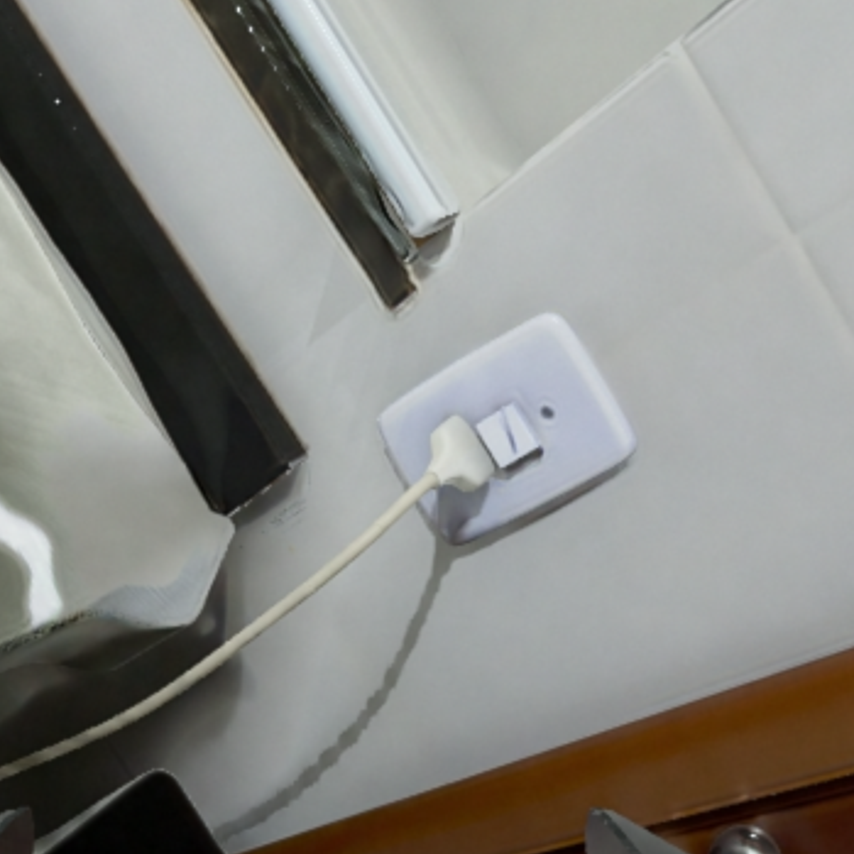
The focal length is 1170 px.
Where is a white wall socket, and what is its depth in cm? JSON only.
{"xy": [588, 436], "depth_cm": 53.3}
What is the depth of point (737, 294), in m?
0.475
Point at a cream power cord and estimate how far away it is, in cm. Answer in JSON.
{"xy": [463, 449], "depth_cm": 55.3}
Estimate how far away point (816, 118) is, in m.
0.432
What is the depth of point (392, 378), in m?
0.588
